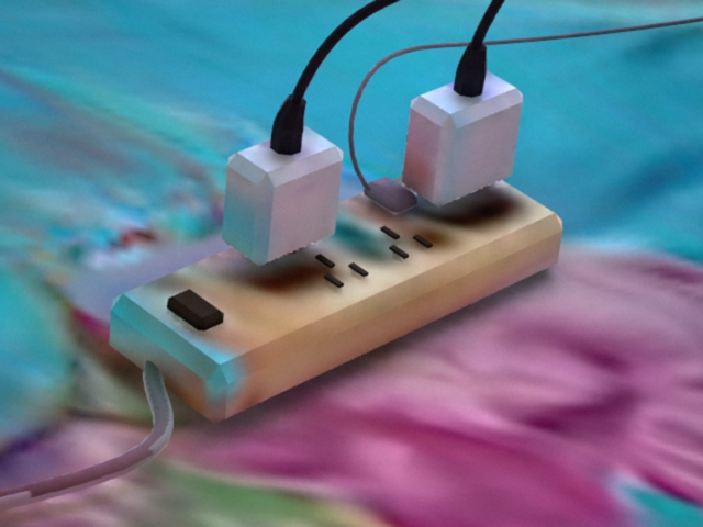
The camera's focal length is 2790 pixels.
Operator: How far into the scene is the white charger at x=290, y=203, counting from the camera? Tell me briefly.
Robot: Close to 96.7 cm.
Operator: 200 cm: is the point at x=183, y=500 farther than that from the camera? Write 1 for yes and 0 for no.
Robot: 0
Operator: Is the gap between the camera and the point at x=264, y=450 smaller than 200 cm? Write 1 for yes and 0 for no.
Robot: 1
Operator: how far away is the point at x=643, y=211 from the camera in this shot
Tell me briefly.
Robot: Looks like 107.9 cm.
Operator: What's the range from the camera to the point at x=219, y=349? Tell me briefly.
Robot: Close to 94.3 cm.
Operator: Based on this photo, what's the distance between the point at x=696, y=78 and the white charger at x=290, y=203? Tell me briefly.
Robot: That's roughly 25.2 cm.
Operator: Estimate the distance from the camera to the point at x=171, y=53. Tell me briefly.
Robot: Approximately 113.7 cm.
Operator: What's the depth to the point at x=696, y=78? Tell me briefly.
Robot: Maybe 114.9 cm.
